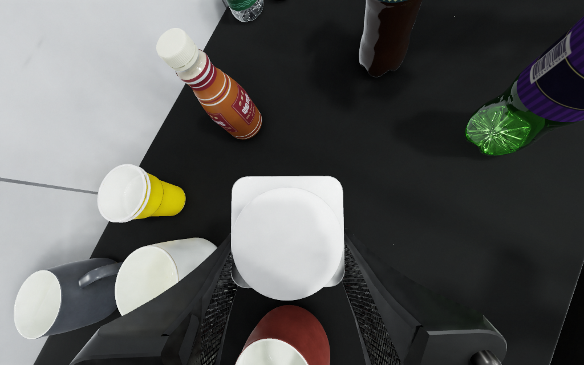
Camera distance of the gray mug @ (49, 296)? Measure in m. Return JSON. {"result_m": 0.311}
Out of the green soda bottle @ (552, 104) and the cola @ (389, 51), which one is the farther away? Return JSON. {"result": "cola"}
In this photo, does the white yogurt carton @ (275, 231) lie less than 0.2 m from the point the shot was taken from? Return JSON. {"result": true}
Let me know the depth of the orange coffee bottle @ (192, 72). Measure in m. Return JSON. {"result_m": 0.215}
If you measured from the camera, how much farther would the spot at (547, 228) be than the spot at (401, 276)? Measure in m. Return JSON. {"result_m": 0.160}
How distant is the yellow paper cup @ (161, 199) from the orange coffee bottle @ (192, 72)? Measure in m. Return JSON. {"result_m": 0.175}
how much farther is the spot at (158, 121) compared to the yellow paper cup @ (161, 199)
Measure in m. Return JSON. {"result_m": 0.092}
I'm wondering how far the cola @ (389, 51) is from the gray mug @ (49, 296). Measure in m. Return JSON. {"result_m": 0.573}
